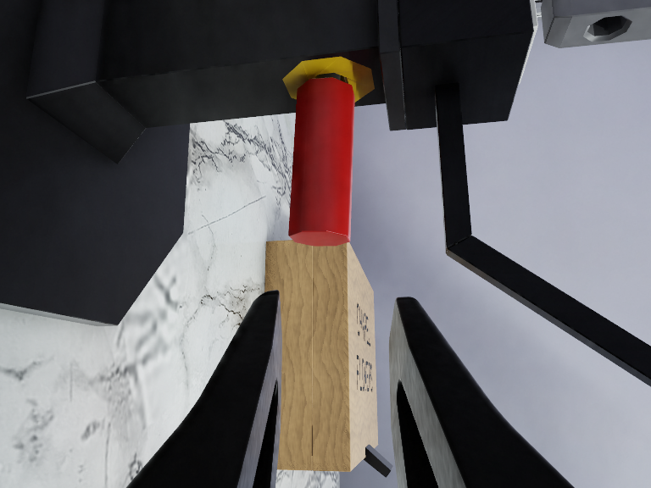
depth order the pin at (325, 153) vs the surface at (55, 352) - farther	surface at (55, 352)
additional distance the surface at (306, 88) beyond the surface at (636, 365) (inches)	1
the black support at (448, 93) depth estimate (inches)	5
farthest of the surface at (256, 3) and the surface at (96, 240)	surface at (96, 240)
